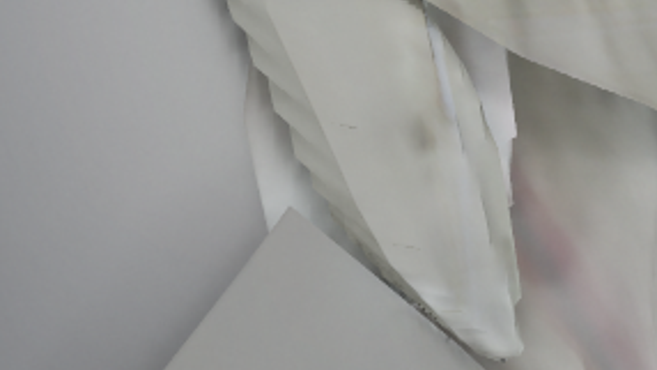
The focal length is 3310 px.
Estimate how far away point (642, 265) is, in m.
1.529
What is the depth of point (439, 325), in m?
1.517
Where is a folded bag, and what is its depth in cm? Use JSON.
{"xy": [387, 155], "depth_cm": 149.8}
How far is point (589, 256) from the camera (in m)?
1.535
